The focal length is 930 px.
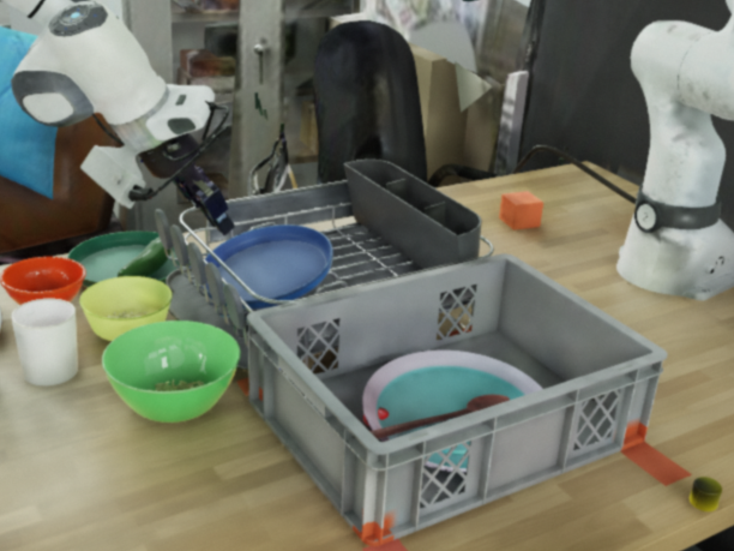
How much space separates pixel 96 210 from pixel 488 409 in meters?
2.347

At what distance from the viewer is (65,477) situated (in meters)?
0.991

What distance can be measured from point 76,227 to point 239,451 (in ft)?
7.156

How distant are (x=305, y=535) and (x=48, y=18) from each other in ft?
2.416

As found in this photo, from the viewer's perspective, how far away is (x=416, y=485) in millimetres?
915

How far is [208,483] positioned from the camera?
993 millimetres

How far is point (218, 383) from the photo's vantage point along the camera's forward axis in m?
1.052

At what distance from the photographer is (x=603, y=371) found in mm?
1006

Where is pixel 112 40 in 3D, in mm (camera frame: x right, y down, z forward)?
(-296, -273, 1094)

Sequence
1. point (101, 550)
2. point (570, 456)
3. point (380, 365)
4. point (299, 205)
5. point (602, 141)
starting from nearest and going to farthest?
point (101, 550)
point (570, 456)
point (380, 365)
point (299, 205)
point (602, 141)

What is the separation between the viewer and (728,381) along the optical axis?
122.6 centimetres

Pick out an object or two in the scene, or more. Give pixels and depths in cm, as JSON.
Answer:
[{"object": "white mug", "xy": [59, 364], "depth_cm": 113.1}, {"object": "dish rack cutlery box", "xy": [377, 202], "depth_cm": 139.9}, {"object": "bright green bowl", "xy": [125, 354], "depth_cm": 112.7}, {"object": "grey dish rack", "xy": [277, 203], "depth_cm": 142.6}, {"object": "orange bowl", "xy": [43, 273], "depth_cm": 133.5}, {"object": "grey plastic crate", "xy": [311, 420], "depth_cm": 100.1}]

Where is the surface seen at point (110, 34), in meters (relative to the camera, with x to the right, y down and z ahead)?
(-0.297, -0.280, 1.093)

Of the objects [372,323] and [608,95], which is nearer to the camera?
[372,323]

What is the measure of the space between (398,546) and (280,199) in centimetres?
65.4

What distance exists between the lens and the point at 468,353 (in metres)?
1.185

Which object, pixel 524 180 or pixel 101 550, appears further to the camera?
pixel 524 180

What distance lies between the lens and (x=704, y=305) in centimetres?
141.6
